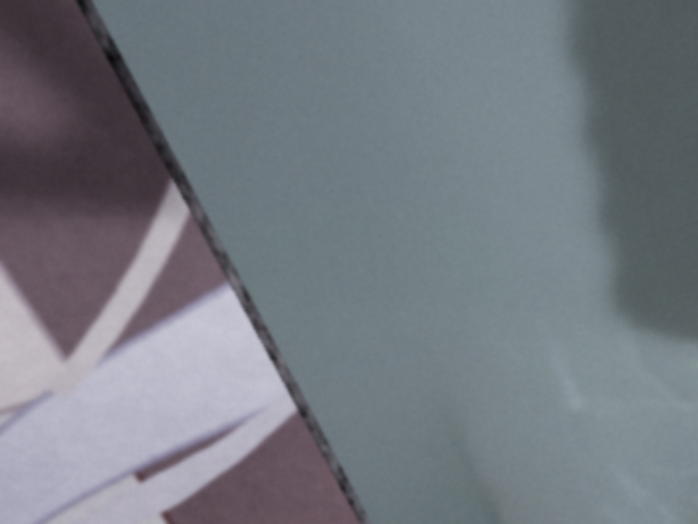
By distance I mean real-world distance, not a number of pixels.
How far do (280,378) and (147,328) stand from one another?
19mm

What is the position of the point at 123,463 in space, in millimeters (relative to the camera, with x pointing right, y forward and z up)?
(-32, 182, -29)

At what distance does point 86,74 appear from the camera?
0.148m

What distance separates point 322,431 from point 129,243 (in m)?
0.039

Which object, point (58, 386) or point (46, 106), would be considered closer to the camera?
point (46, 106)

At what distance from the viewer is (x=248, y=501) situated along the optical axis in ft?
0.609

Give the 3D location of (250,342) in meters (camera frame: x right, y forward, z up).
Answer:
(-0.013, 0.169, -0.011)

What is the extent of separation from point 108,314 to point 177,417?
1.9 cm

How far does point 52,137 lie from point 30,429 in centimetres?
4.7

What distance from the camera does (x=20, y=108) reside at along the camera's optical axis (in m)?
0.151

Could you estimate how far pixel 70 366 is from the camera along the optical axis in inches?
6.79

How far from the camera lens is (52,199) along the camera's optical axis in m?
0.158

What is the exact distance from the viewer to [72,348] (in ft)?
0.560

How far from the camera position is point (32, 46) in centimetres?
14.6

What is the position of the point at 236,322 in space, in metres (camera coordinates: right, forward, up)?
(-0.015, 0.167, -0.008)

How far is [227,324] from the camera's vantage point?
0.168m

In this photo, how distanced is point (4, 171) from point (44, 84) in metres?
0.013

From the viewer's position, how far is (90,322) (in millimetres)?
168
